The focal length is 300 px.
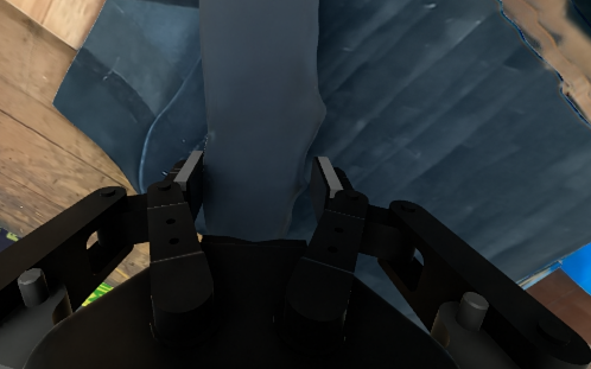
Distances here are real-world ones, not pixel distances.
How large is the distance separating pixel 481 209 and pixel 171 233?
22.5 cm

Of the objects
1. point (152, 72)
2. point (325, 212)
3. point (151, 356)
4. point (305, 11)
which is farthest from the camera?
point (152, 72)

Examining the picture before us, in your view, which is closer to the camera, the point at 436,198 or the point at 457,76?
the point at 457,76

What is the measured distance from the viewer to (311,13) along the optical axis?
0.120 metres

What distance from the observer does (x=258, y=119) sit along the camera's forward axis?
13.4cm

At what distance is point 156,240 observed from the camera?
7.4 cm

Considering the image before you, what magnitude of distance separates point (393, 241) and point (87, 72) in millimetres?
211

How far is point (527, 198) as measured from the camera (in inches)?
9.22

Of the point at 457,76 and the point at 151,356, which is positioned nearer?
the point at 151,356

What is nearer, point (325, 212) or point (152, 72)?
point (325, 212)

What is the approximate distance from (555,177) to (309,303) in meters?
0.241

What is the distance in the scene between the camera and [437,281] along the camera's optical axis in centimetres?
9.3

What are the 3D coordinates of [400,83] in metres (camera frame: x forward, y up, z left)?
(0.183, 0.062, -0.061)

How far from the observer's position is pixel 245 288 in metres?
0.072

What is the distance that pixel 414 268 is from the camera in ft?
0.377

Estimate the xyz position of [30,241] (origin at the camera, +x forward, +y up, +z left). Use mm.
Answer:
(75, -15, 72)

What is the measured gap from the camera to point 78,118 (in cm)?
19.1

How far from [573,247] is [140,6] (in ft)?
1.228

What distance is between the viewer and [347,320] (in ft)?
0.226

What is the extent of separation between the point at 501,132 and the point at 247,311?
0.204m

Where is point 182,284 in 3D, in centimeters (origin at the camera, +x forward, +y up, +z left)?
(6.0, -2.0, 2.3)

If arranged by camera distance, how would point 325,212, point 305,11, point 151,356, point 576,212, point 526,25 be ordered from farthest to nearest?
point 576,212, point 526,25, point 305,11, point 325,212, point 151,356

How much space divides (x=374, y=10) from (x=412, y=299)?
139 mm
